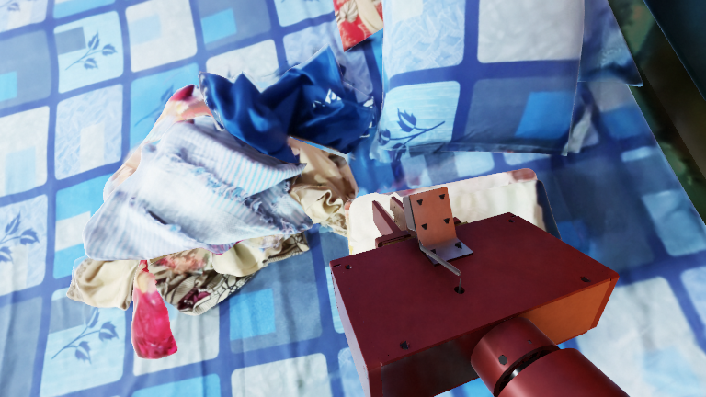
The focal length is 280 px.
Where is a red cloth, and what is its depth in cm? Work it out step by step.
Pixel: (153, 314)
Endpoints: (135, 273), (158, 359)
Span in pixels = sqrt((158 - 135)^2 + (359 - 273)^2) = 89 px
Actual span ≈ 16.3 cm
Distance = focal length * actual span / span in pixels = 280 * 16.3 / 89 = 51.3 cm
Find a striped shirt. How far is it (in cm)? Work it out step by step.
Pixel: (211, 191)
Endpoints: (190, 118), (198, 247)
Span in pixels = sqrt((198 - 190)^2 + (247 - 118)^2) = 129 px
Actual span ≈ 23.4 cm
Distance = focal length * actual span / span in pixels = 280 * 23.4 / 129 = 50.8 cm
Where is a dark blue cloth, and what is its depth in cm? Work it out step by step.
Pixel: (291, 100)
Endpoints: (221, 123), (363, 93)
Span in pixels = sqrt((363 - 221)^2 + (123 - 93)^2) = 145 px
Actual span ≈ 29.4 cm
Distance = focal length * actual span / span in pixels = 280 * 29.4 / 145 = 56.8 cm
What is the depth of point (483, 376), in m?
0.13
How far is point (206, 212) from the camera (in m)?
0.48
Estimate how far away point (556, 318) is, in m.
0.14
